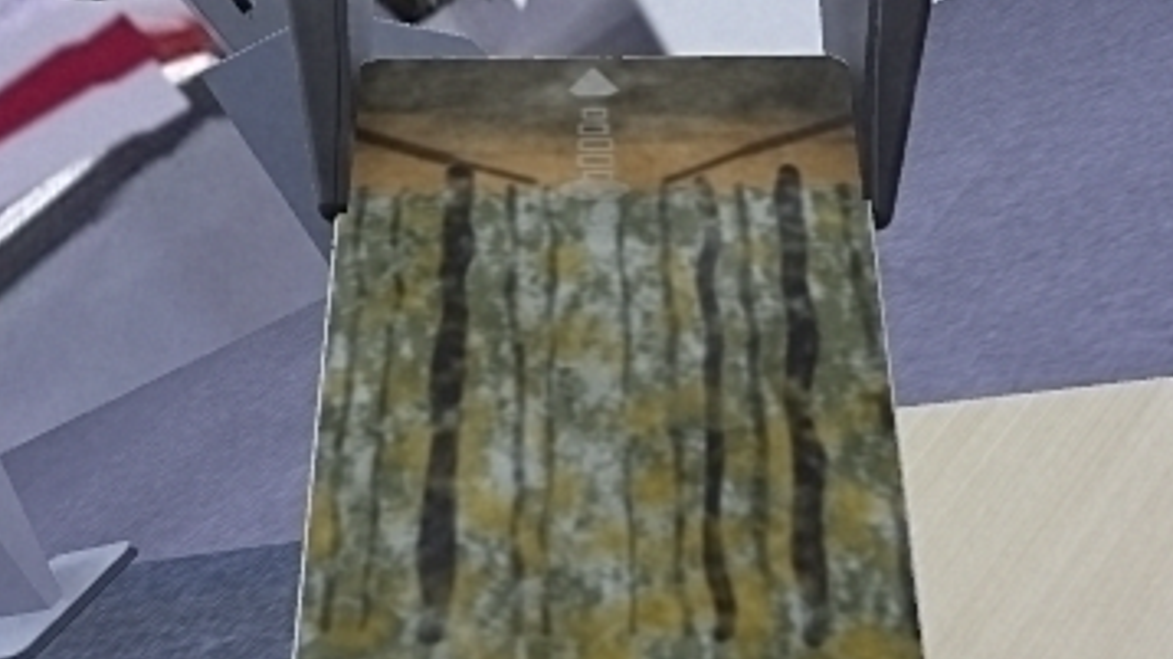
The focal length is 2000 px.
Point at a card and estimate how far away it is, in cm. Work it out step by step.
Pixel: (702, 486)
Edges: (314, 432), (896, 432)
Apparent size = 896 - 314 = 582 px
Physical size ~ 5.4 cm
Distance from the camera = focal length * physical size / apparent size = 2000 * 5.4 / 582 = 18.6 cm
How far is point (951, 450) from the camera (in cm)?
65.2
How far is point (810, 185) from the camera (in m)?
0.203
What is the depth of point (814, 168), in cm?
20.4
